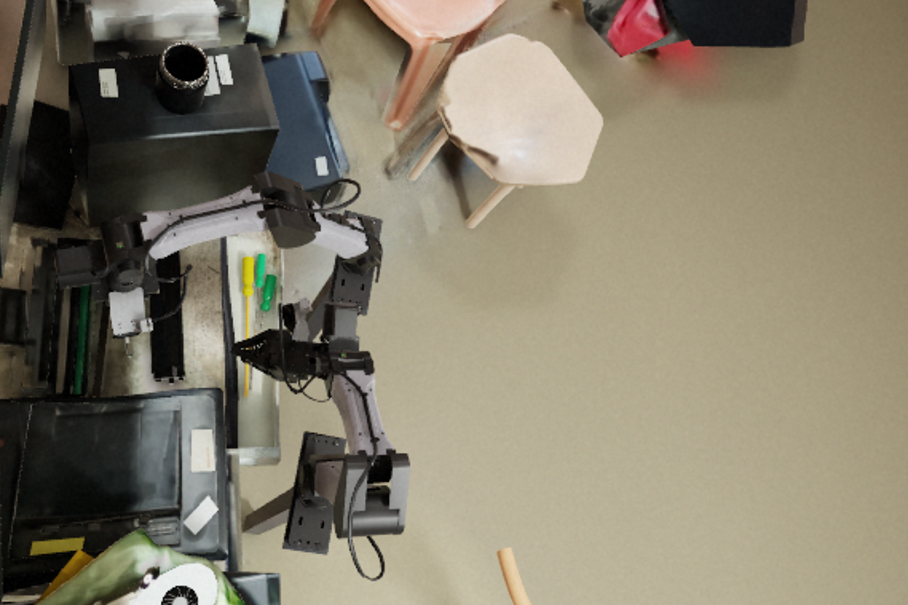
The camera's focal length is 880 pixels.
- Give the true size of the open black jar along its longest axis.
- Somewhere around 11 cm.
- For a 3.8 cm opening, is the open black jar narrow enough? Write 1 for yes and 0 for no.
- 0
- I want the one farther from the camera, the open black jar or the beige stool.
- Looks like the beige stool.
- Camera-to-black monitor range?
- Depth: 157 cm.
